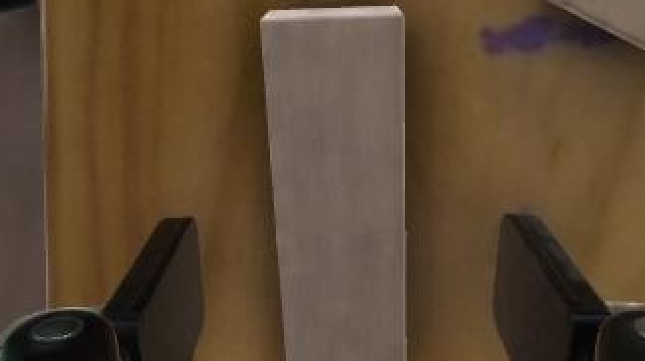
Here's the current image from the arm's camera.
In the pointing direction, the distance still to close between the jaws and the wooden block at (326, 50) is 0.9 centimetres.
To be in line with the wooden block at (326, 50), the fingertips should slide 0.4 centimetres left.
